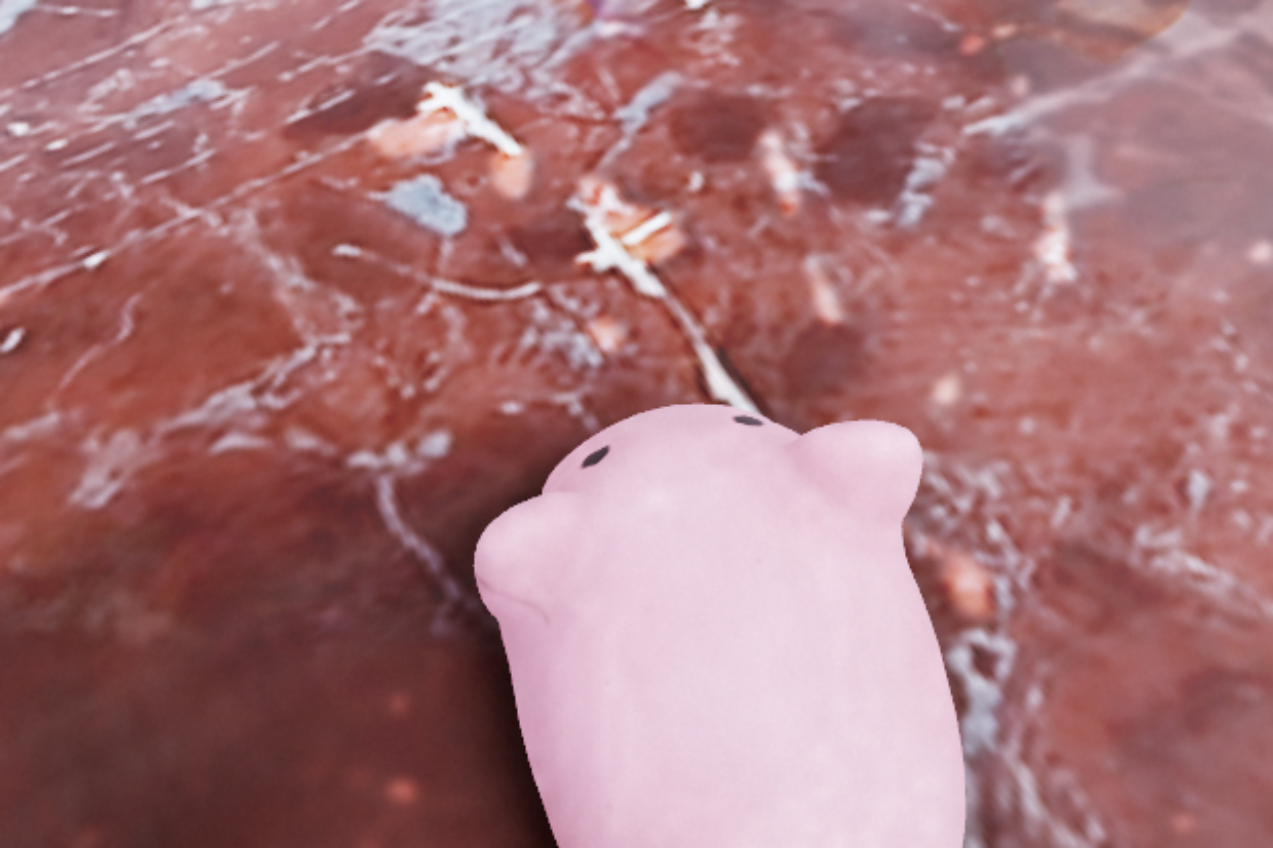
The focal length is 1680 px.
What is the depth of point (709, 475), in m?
0.12
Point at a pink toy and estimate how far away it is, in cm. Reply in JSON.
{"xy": [781, 692], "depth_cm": 10.9}
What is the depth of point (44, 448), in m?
0.15
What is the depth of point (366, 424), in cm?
14.9
